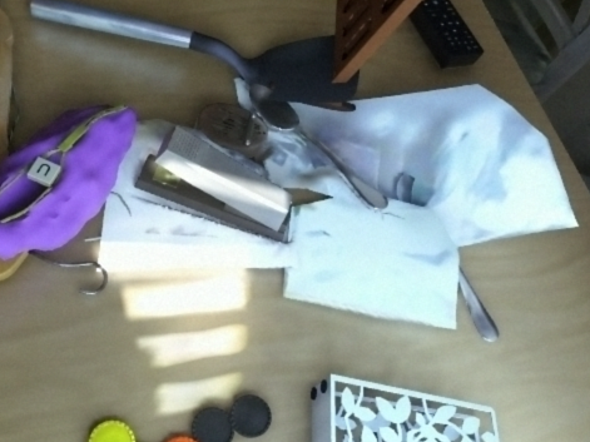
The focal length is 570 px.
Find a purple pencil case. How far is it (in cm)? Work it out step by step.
Pixel: (28, 221)
Edge pixels: (9, 156), (79, 229)
Span in pixels = √((79 − 9)² + (229 − 156)²) = 101 px
Real span ≈ 7.8 cm
Depth = focal length × real span ÷ span in pixels = 570 × 7.8 ÷ 101 = 44.0 cm
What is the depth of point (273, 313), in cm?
49.9
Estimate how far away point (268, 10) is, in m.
0.673
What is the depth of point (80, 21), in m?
0.569
